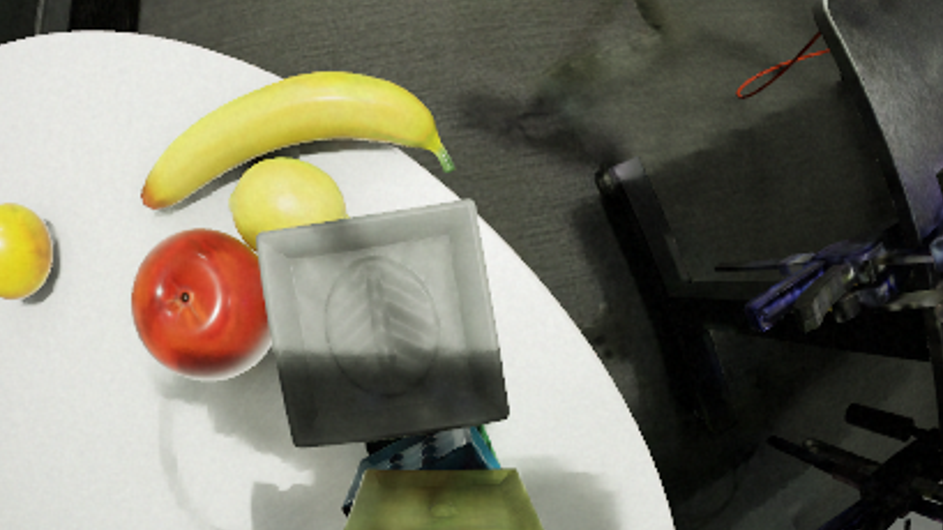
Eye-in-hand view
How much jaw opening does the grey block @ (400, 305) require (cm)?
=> Approx. 5.3 cm
